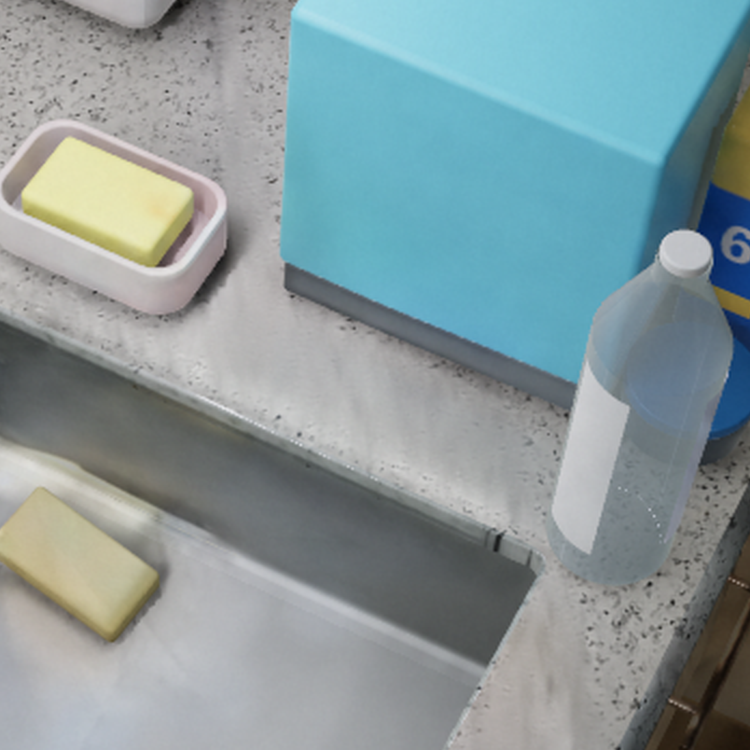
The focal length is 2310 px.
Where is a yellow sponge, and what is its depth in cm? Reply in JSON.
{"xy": [37, 533], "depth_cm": 146.1}
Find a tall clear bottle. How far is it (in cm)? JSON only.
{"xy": [617, 522], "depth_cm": 126.1}
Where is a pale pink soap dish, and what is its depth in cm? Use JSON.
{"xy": [57, 257], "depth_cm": 138.9}
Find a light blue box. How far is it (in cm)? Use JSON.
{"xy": [477, 44], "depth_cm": 122.5}
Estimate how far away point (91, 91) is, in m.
1.50
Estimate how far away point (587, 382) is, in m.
1.20
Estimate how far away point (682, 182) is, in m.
1.28
